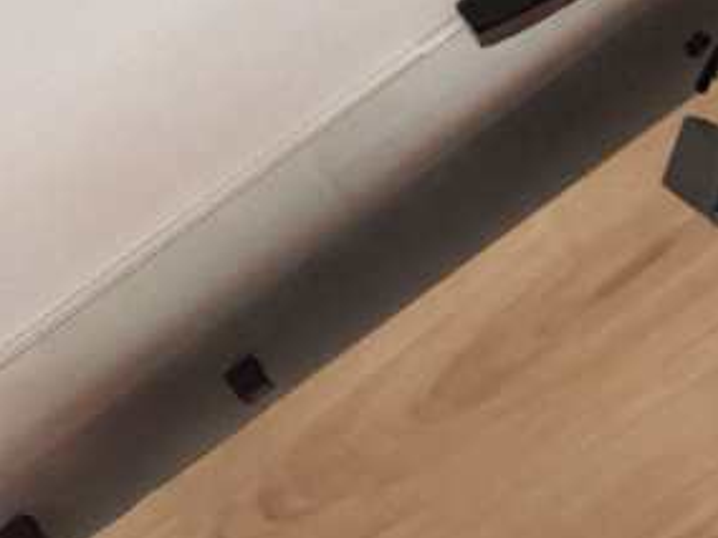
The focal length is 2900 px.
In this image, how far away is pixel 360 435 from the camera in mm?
1980

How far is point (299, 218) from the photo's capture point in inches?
80.25

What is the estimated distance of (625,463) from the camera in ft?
6.404

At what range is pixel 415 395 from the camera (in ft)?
6.494

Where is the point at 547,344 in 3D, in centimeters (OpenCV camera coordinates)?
(12.8, 5.2, 197.3)

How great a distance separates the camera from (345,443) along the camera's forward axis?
1.981 m

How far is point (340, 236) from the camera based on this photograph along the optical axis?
2153 mm

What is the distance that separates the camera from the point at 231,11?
1513 mm

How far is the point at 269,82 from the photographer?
1655mm

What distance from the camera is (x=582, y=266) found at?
1978 millimetres

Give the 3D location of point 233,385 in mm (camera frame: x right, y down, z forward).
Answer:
(-98, 91, 2292)
